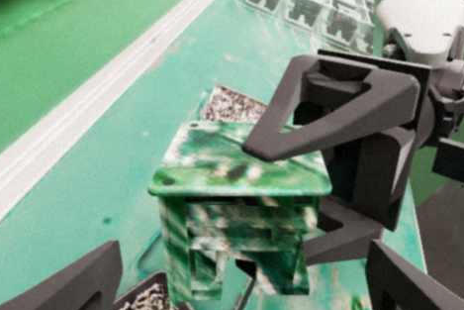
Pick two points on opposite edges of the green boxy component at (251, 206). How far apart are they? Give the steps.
Physical size ~ 5.5 cm
Endpoints: (160, 215), (319, 201)
Apparent size = sqrt((319 - 160)**2 + (215 - 201)**2) = 160 px
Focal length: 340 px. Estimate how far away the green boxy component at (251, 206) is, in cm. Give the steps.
Depth = focal length * physical size / apparent size = 340 * 5.5 / 160 = 11.7 cm
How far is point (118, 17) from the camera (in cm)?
52.6
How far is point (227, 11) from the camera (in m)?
0.667
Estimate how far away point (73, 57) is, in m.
0.427
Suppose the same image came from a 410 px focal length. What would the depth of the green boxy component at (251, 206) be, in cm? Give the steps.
Depth = focal length * physical size / apparent size = 410 * 5.5 / 160 = 14.1 cm
